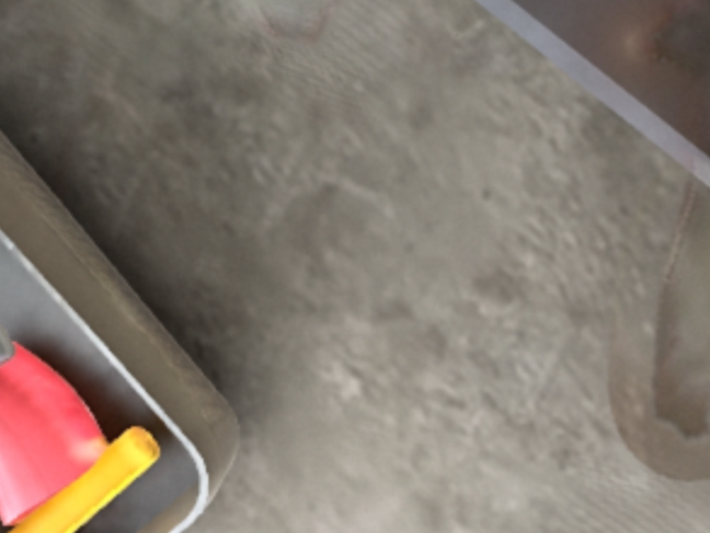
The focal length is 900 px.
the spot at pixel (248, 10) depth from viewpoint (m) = 0.24
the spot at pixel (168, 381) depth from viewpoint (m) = 0.21
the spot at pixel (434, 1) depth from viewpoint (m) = 0.24
